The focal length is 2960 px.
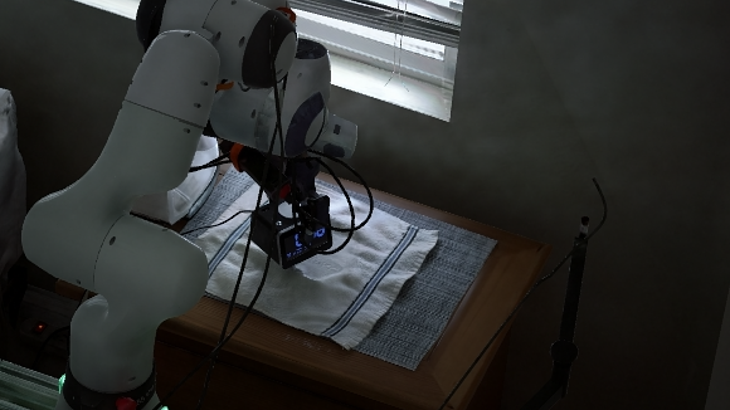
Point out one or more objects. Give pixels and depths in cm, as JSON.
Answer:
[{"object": "gray placemat", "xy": [436, 277], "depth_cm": 453.3}, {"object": "power strip", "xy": [32, 333], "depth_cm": 523.4}]

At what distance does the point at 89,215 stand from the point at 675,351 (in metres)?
1.31

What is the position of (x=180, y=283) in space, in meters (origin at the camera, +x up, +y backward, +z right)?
(-0.099, -3.736, -0.233)

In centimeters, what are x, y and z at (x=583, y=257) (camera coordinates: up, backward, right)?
(-6.9, -389.5, 28.7)

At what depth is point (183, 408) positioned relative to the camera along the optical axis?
15.022 ft

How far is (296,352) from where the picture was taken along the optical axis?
14.379 feet

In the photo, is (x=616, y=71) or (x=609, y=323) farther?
(x=609, y=323)

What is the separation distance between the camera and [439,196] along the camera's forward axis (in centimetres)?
474.6

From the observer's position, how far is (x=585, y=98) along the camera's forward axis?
14.788 ft

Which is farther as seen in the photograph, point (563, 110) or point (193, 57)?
point (563, 110)

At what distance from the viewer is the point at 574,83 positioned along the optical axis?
449.9cm

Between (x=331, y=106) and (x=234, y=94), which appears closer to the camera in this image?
(x=234, y=94)

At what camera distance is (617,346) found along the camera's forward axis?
15.695 feet

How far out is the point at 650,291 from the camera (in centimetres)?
468.5

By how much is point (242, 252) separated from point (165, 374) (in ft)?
0.73

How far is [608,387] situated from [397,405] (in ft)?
2.01

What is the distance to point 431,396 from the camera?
4.33 metres

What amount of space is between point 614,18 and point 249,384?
2.560 feet
